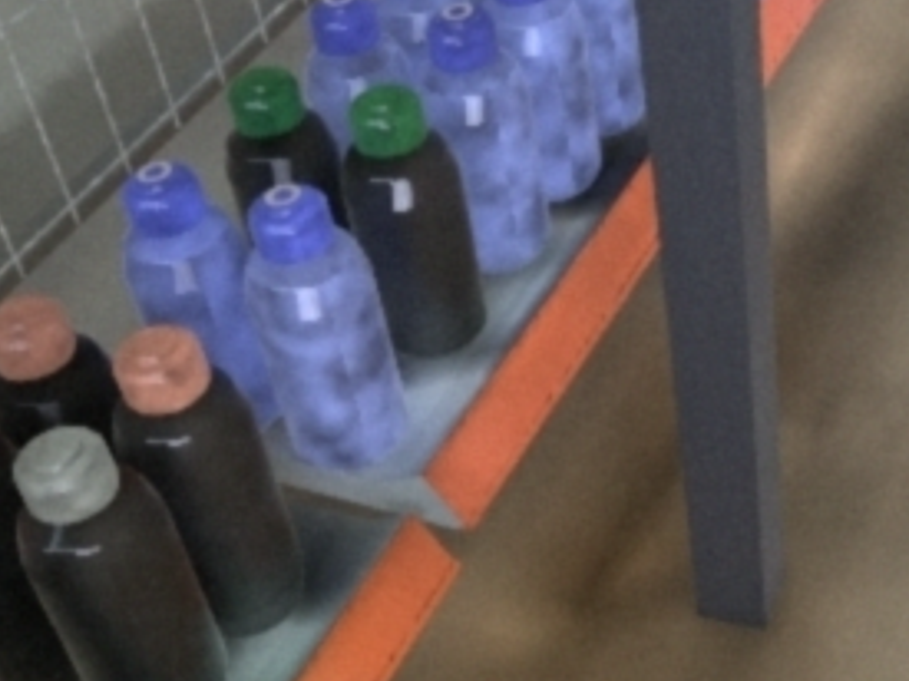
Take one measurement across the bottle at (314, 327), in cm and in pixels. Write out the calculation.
Actual size ≈ 6.3 cm
Endpoints: (261, 346), (380, 306)
Apparent size = sqrt((380 - 261)^2 + (346 - 306)^2) = 126 px
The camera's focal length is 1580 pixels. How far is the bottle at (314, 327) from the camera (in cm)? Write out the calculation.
Distance = focal length * actual size / apparent size = 1580 * 6.3 / 126 = 79.0 cm
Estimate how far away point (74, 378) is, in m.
0.746
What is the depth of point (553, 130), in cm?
97.8
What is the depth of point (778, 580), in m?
0.934
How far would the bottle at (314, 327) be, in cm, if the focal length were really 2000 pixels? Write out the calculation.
Distance = focal length * actual size / apparent size = 2000 * 6.3 / 126 = 100.0 cm
